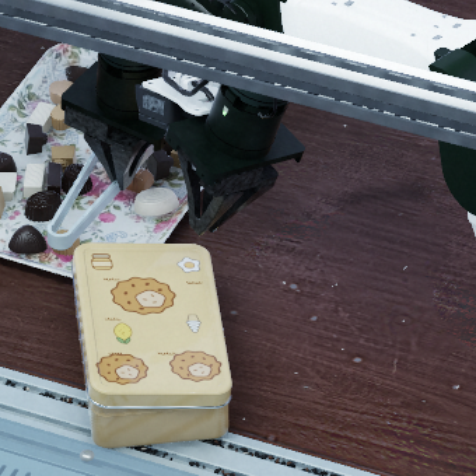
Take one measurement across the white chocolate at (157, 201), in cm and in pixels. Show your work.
Physical span ≈ 4.0 cm
Edges: (134, 201), (178, 201)
Apparent span = 178 − 134 = 44 px
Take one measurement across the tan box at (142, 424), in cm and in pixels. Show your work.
Physical span ≈ 11.6 cm
Edges: (89, 421), (228, 430)
Apparent span = √((228 − 89)² + (430 − 421)²) = 139 px
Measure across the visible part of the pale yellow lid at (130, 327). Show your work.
Physical span ≈ 12.3 cm
Edges: (79, 334), (221, 316)
Apparent span = √((221 − 79)² + (334 − 316)²) = 143 px
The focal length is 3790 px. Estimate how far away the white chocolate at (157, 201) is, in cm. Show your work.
Depth = focal length × physical span / apparent span = 3790 × 4.0 / 44 = 344.5 cm
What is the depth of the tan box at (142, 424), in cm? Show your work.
Depth = focal length × physical span / apparent span = 3790 × 11.6 / 139 = 316.3 cm
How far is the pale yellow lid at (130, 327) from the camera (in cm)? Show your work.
Depth = focal length × physical span / apparent span = 3790 × 12.3 / 143 = 326.0 cm
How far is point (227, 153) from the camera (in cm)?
303.9
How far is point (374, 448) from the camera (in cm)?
314.8
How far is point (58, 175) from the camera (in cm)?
339.0
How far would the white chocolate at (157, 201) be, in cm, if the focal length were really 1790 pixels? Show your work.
Depth = focal length × physical span / apparent span = 1790 × 4.0 / 44 = 162.7 cm
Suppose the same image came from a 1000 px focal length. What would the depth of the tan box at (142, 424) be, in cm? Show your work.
Depth = focal length × physical span / apparent span = 1000 × 11.6 / 139 = 83.5 cm
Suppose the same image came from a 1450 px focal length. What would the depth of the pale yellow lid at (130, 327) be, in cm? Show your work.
Depth = focal length × physical span / apparent span = 1450 × 12.3 / 143 = 124.7 cm
